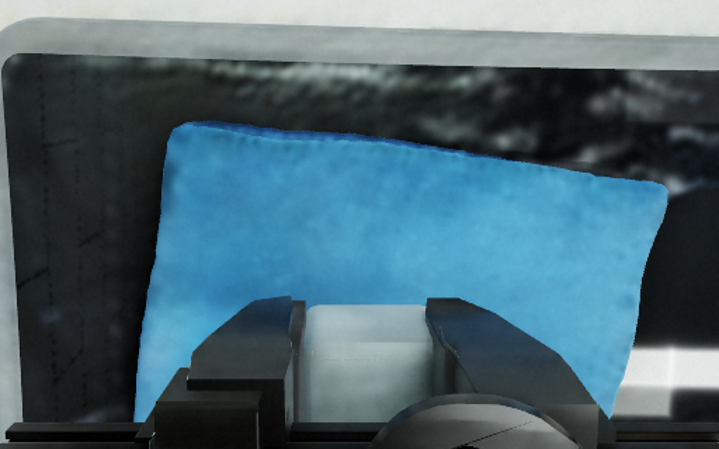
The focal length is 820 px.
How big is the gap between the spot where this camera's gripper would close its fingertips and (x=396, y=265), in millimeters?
36

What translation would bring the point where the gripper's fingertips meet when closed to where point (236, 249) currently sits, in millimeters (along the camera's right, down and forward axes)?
(-29, -21, 30)

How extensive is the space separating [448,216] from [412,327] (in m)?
0.048

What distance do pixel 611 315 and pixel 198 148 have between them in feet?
0.325

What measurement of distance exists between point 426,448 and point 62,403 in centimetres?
13.0

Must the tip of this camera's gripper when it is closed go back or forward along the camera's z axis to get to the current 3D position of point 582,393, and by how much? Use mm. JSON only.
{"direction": "back", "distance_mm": 50}

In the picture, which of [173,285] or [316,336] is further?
[173,285]

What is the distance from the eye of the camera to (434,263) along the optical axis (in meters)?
0.183

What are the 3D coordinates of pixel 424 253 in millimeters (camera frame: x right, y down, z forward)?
(15, 6, 183)

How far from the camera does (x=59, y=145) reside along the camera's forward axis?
0.185 m

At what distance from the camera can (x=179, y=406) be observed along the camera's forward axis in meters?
0.101

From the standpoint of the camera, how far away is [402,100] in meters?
0.184

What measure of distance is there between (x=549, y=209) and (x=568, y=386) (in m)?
0.082

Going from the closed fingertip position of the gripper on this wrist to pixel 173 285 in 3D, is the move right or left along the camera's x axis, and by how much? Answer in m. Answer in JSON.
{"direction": "left", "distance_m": 0.044}

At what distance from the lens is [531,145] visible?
0.186 meters

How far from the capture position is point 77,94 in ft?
0.600

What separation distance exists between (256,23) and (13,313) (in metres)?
0.088

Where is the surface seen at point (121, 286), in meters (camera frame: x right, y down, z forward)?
(-0.056, 0.015, 0.191)

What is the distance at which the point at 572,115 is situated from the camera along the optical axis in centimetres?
18.5

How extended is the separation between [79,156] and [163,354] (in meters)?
0.049

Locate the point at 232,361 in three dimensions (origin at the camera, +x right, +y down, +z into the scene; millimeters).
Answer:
(-17, 19, 110)

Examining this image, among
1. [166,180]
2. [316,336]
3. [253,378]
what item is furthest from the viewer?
[166,180]

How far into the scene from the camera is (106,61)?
0.182 m

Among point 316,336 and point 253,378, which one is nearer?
point 253,378

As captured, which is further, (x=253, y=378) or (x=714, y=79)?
(x=714, y=79)

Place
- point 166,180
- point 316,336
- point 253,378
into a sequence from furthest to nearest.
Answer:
point 166,180
point 316,336
point 253,378

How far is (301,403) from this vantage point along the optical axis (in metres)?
0.126
